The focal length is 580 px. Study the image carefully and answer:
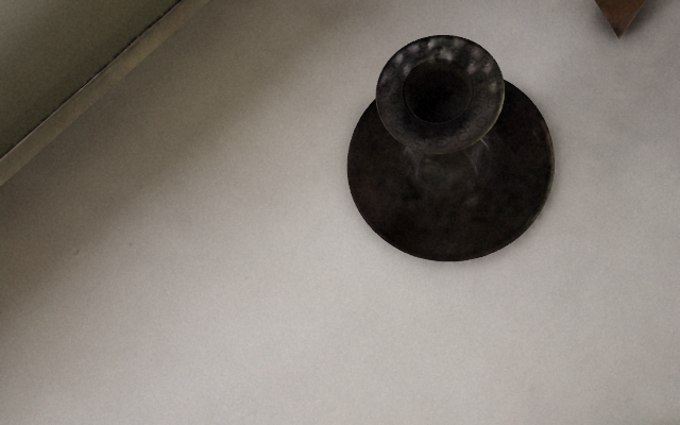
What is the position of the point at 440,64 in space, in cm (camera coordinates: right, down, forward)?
(3.3, -4.9, 19.1)

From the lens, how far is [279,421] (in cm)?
26.7

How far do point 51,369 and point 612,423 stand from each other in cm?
26.6

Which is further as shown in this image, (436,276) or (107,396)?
(107,396)

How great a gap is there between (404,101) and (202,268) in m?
0.15

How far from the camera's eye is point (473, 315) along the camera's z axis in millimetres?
259

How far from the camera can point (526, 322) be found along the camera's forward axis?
0.25 m

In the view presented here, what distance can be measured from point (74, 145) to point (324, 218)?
5.85 inches

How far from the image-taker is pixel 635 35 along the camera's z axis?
10.52 inches

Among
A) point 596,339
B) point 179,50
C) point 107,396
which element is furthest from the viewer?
point 179,50

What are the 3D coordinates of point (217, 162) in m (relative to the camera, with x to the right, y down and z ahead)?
(-0.063, -0.026, 0.298)

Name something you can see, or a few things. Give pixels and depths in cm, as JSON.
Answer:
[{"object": "dark candlestick holder", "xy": [444, 173], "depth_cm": 23.7}]

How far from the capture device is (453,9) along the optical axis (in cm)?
28.8

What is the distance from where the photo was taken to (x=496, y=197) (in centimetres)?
25.4

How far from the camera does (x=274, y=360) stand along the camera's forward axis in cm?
27.3

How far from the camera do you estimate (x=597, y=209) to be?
0.841ft

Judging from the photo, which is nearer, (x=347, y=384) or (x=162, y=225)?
(x=347, y=384)

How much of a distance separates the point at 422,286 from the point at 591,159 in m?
0.10
